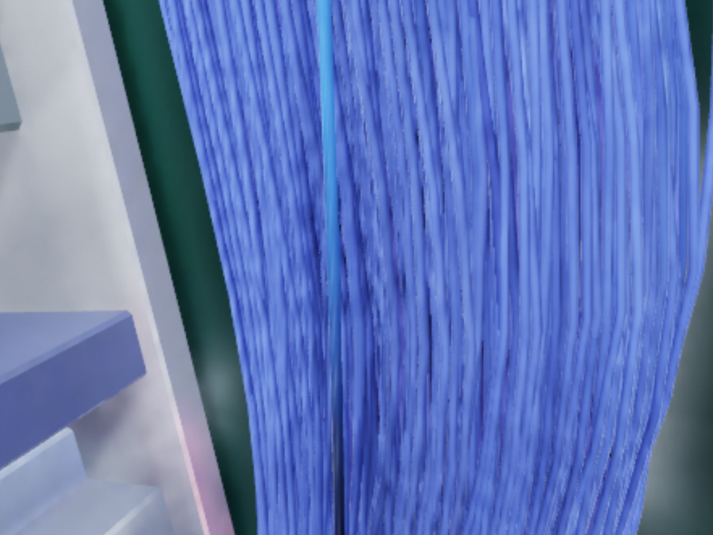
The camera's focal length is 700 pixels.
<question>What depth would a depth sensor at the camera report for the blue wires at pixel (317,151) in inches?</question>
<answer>4.1 inches.</answer>
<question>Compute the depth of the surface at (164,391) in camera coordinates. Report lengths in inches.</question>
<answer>5.7 inches.</answer>
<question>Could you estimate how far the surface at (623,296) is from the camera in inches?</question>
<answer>4.0 inches.</answer>
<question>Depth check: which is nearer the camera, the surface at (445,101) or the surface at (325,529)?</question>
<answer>The surface at (445,101).</answer>
